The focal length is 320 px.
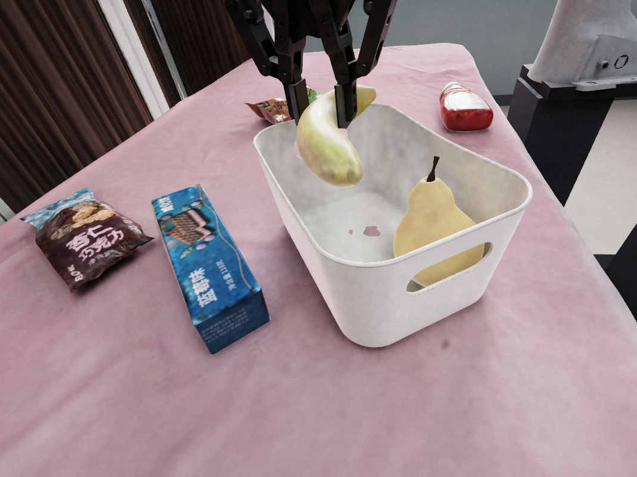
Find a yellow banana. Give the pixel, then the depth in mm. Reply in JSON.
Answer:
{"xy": [343, 169], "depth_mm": 186}

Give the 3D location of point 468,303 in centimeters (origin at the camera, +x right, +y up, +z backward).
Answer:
(12.8, -5.6, -25.9)

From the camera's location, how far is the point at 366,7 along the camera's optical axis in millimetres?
218

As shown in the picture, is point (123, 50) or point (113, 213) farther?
point (123, 50)

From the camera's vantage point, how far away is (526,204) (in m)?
0.193

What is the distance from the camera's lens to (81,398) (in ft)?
0.863

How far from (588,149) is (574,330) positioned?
61.9cm

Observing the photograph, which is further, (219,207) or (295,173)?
(219,207)

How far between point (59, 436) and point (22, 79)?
0.599 m

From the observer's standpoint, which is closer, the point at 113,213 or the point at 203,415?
the point at 203,415

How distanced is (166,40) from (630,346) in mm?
1358

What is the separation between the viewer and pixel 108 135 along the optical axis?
0.752 meters

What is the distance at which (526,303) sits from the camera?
0.868ft

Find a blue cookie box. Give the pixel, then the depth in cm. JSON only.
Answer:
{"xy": [218, 302], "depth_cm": 25.8}

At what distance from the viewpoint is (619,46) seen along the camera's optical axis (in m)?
0.527

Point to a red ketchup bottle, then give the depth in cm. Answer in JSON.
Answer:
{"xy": [470, 115], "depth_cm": 49.6}

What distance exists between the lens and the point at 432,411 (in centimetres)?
21.3

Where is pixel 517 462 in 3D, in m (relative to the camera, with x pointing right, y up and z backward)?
(0.121, -0.136, -0.184)

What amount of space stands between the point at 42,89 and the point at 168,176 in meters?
0.302

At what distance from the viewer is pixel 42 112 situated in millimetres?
598
